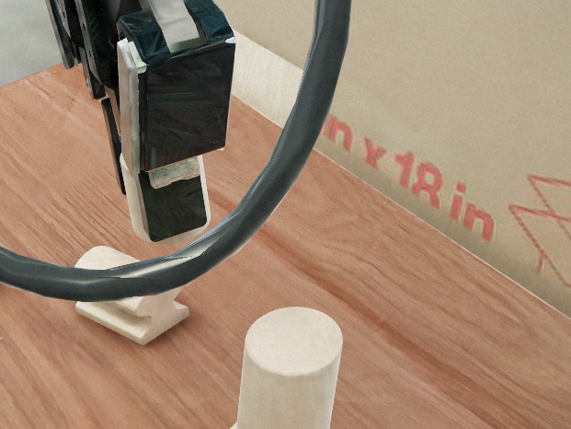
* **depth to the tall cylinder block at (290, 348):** 35.6cm
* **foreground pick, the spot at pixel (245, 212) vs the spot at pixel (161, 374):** The spot at pixel (245, 212)
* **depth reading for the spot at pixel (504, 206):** 62.5cm
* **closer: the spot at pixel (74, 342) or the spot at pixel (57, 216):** The spot at pixel (74, 342)
